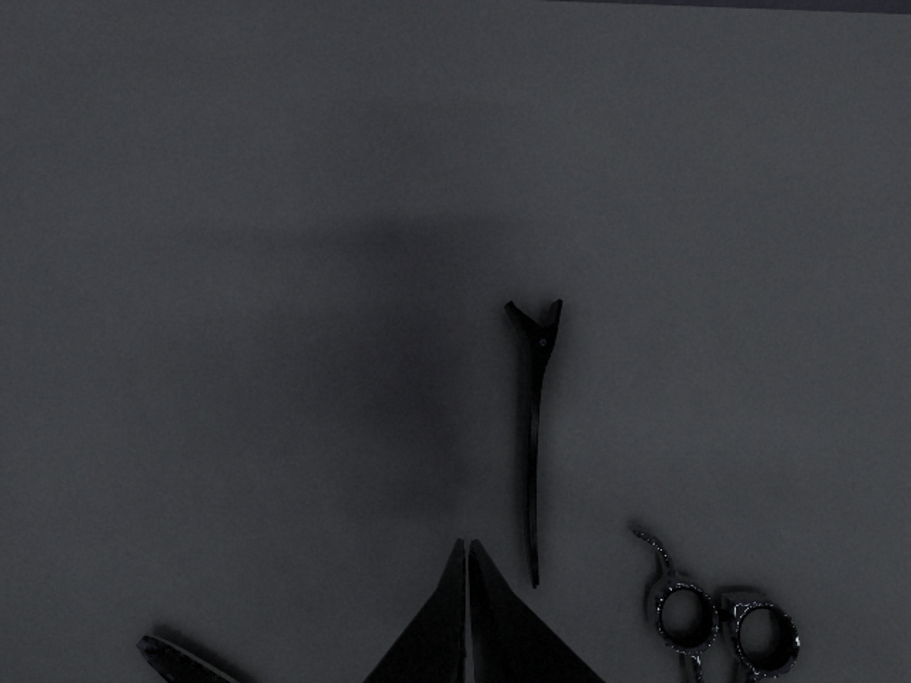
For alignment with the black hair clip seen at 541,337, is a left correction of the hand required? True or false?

False

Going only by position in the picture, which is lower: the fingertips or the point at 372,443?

The fingertips

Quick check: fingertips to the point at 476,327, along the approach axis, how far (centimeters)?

6.0 centimeters

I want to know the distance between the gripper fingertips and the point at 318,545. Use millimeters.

66 millimeters

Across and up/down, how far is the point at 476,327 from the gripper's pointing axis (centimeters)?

Right by 0.6 centimeters, up by 5.2 centimeters

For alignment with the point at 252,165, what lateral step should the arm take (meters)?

Left by 0.103 meters

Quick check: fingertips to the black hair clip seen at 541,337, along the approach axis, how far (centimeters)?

4.7 centimeters

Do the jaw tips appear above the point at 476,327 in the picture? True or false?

False

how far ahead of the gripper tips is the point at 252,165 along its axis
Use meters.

0.097 meters

